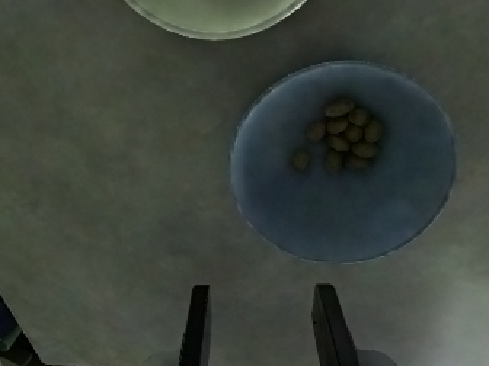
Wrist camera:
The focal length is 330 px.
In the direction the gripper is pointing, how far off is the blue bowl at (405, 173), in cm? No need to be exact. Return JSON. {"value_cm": 14}
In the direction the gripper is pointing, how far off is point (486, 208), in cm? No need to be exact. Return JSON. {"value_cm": 15}
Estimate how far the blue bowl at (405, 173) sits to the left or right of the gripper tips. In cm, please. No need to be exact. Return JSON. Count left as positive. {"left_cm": -12}
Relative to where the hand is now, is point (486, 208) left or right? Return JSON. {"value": "right"}
